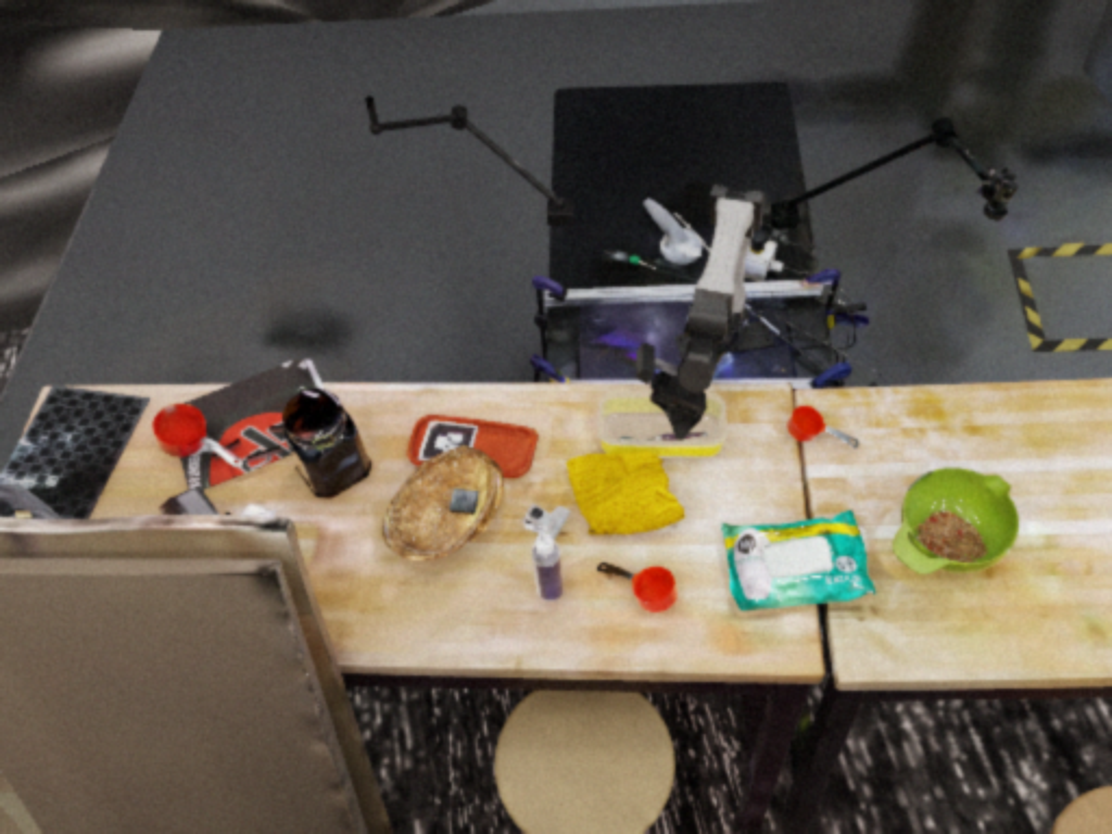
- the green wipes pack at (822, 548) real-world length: 0.2 m
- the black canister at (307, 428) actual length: 0.2 m
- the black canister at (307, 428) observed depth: 1.9 m
